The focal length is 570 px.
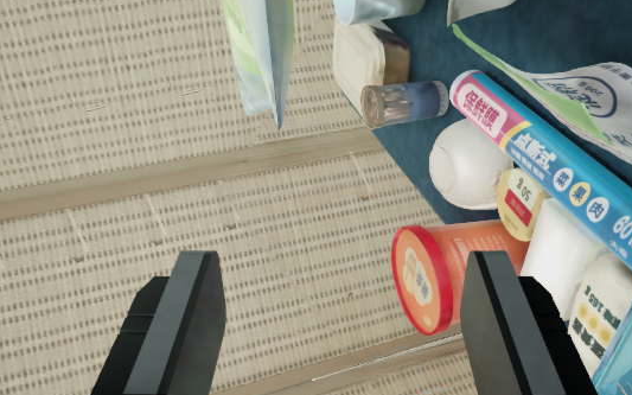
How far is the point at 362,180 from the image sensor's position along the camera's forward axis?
1287 mm

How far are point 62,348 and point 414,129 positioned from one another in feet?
2.611

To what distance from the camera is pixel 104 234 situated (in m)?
1.160

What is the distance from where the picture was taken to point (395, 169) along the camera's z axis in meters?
1.309

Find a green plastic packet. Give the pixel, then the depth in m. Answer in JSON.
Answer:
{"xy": [262, 82], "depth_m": 0.244}

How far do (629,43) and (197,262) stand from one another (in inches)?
16.55

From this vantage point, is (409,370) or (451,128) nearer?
(451,128)

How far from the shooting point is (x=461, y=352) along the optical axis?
1.235 metres

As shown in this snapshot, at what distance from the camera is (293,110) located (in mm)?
1230

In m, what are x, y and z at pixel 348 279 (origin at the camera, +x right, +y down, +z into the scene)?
(0.070, 0.179, 1.239)

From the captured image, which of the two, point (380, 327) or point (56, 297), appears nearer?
point (56, 297)

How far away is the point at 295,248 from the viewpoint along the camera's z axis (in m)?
1.228

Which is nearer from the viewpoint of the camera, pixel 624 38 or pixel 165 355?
pixel 165 355

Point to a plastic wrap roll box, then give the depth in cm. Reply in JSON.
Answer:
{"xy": [608, 206], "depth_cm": 41.1}

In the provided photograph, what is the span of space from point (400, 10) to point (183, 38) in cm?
55.8

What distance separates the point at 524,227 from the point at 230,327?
77.1 centimetres

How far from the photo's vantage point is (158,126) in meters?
1.159

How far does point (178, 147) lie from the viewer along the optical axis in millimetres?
1188

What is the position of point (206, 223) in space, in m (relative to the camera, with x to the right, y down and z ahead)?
(-0.229, 0.055, 1.203)
